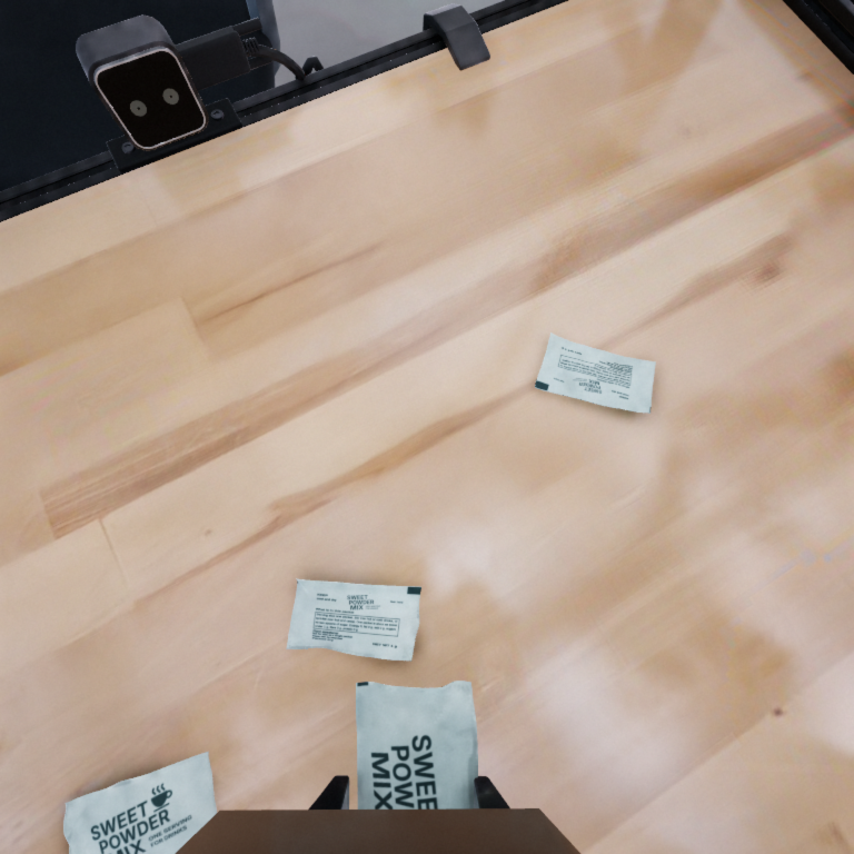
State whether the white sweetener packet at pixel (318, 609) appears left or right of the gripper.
left
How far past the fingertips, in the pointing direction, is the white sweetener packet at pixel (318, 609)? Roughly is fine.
9cm
